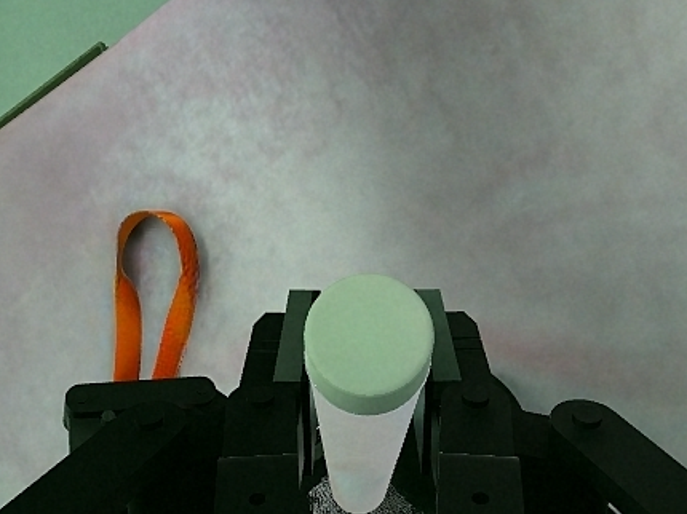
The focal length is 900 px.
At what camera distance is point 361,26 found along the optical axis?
1.553ft

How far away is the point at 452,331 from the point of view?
18.4cm

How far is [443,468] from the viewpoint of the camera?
0.132 metres

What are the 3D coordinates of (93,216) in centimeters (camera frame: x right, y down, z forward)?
(-15.6, -2.5, 56.2)

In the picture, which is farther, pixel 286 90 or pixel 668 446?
pixel 286 90

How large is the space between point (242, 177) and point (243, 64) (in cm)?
6.4

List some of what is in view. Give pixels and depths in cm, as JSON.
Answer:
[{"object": "slender cylinder", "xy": [357, 447], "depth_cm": 17.9}, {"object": "orange lanyard", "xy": [187, 253], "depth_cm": 51.8}]

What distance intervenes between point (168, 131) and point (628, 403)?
0.300 meters

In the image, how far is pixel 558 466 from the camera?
0.148 meters

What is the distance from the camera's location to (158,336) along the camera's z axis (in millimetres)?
545

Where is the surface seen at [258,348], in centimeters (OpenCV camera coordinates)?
(-1.7, 1.8, 17.9)

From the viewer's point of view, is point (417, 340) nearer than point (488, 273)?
Yes

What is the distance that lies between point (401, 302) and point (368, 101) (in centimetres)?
34.7

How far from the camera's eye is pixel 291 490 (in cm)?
12.8

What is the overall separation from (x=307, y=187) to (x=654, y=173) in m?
0.183

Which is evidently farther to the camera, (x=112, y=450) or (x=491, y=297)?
(x=491, y=297)

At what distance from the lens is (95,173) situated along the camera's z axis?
0.560 metres

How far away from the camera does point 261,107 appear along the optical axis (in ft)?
1.652
